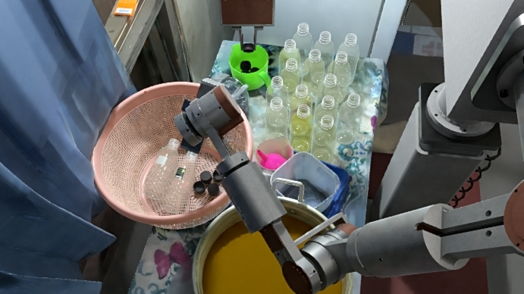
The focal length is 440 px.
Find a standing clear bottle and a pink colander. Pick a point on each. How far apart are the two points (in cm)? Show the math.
Standing clear bottle: at (323, 146), depth ≈ 115.0 cm
Pink colander: at (150, 217), depth ≈ 97.3 cm
Gap in the image plane ≈ 45.2 cm
Depth gap = 115.0 - 97.3 = 17.7 cm
Total distance = √(gap in the image plane² + depth gap²) = √(45.2² + 17.7²) = 48.5 cm
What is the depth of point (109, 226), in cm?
136.1
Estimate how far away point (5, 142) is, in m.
0.738
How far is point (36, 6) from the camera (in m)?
0.774
